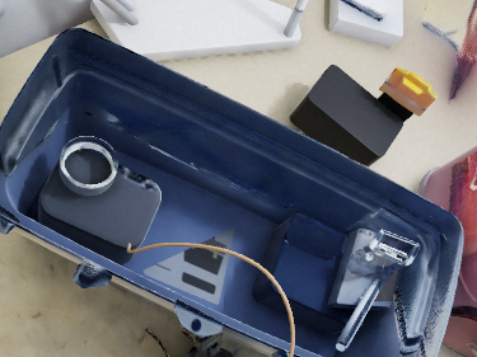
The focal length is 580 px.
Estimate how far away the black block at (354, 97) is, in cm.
63.4
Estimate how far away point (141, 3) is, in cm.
62.8
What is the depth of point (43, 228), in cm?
44.4
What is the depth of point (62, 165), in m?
0.483
